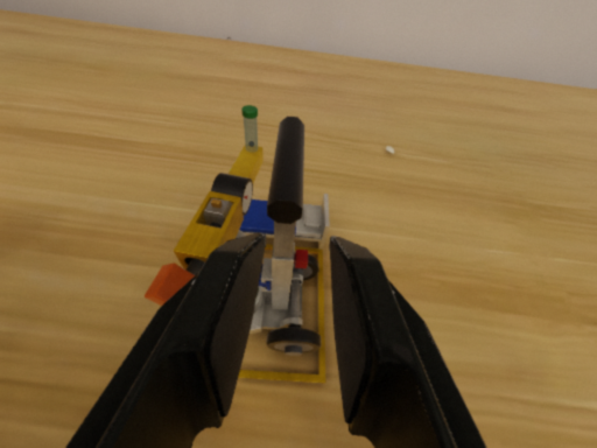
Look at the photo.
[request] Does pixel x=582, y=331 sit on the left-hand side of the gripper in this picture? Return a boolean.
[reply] False
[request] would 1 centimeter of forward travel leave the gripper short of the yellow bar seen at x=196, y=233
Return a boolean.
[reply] True
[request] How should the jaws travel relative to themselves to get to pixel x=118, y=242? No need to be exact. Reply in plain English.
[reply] 22 centimeters to the left, 11 centimeters down and 15 centimeters forward from the fingertips.
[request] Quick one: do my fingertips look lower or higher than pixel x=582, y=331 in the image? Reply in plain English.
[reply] In the image, the fingertips appear higher than pixel x=582, y=331.
